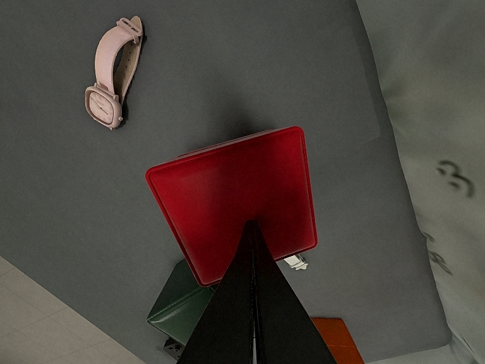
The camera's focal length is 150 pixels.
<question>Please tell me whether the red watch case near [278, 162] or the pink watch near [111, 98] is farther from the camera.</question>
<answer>The pink watch</answer>
